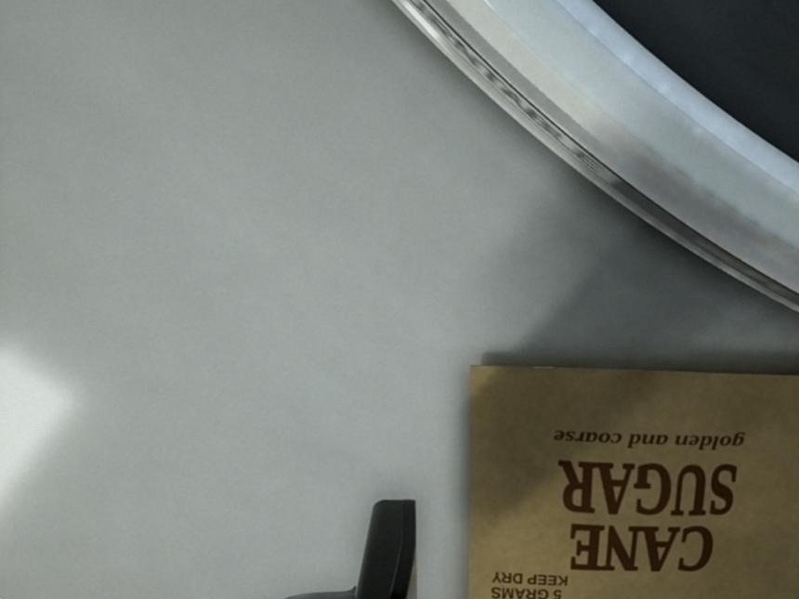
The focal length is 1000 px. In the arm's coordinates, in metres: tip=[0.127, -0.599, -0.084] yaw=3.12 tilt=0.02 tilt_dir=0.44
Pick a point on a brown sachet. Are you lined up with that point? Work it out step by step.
Brown sachet: at (551, 510)
Going straight down, the gripper lands at: (621, 526)
Offset right in the picture ≈ -0.012 m
Offset up in the picture ≈ 0.002 m
Picture right, in the arm's axes = (cos(yaw), sin(yaw)) = (cos(3.12), sin(3.12)) = (-1.000, 0.022)
Picture up, in the arm's axes = (-sin(yaw), cos(yaw)) = (-0.022, -1.000)
Move = offset right × picture right + offset up × picture up = -0.012 × (-1.000, 0.022) + 0.002 × (-0.022, -1.000) = (0.012, -0.002) m
New position = tip + move = (0.127, -0.599) + (0.012, -0.002) = (0.139, -0.601) m
Distance to move = √(0.012² + (-0.002)²) = 0.012 m
Lined up (within 0.02 m)? 0.012 < 0.02, so yes
